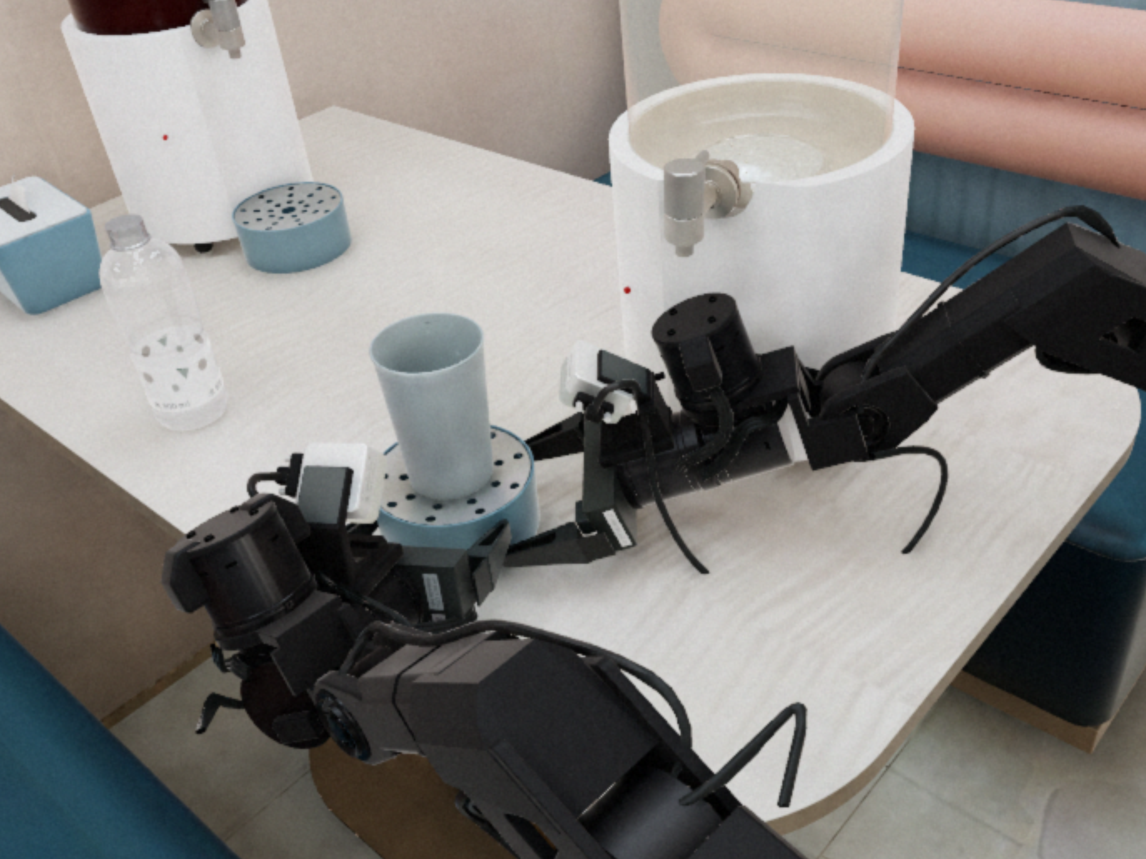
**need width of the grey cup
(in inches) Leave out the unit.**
2.6

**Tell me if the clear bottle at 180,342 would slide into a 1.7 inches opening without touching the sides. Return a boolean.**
False

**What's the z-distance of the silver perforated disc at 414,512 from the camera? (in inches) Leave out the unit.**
30.0

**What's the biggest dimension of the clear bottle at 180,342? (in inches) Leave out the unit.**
6.3

